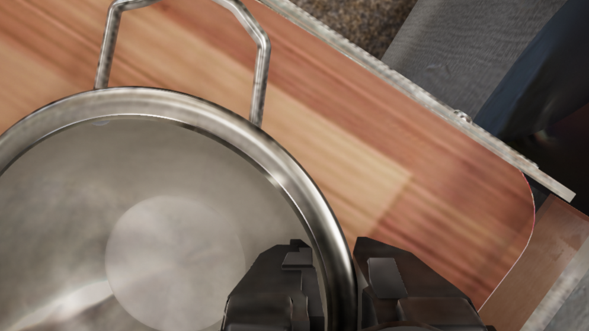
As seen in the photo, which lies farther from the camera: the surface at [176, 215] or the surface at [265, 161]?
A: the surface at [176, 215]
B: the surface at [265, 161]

A

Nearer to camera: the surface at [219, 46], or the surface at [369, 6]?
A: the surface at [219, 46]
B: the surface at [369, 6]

A

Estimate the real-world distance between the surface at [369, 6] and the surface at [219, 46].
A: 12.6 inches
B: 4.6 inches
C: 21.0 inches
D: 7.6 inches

C

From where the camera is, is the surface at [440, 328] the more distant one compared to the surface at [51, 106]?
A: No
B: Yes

A

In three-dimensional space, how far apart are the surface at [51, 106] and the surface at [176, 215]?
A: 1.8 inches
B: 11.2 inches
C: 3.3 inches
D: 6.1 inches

A

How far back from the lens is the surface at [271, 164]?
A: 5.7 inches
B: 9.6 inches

A

